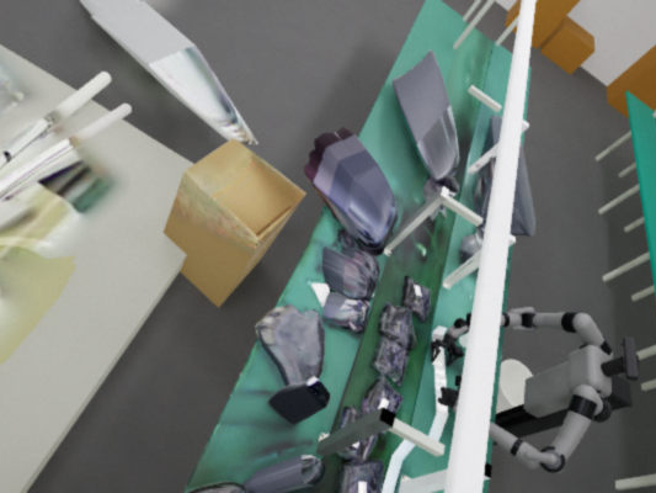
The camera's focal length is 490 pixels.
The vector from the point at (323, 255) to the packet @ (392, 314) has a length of 1.4 feet.
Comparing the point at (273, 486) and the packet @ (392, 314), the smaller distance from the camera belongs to the point at (273, 486).
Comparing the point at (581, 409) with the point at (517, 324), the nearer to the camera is the point at (581, 409).
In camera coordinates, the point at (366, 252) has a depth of 7.7 feet.
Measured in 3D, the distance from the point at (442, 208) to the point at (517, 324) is 2.6 feet.
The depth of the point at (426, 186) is 9.1 feet.
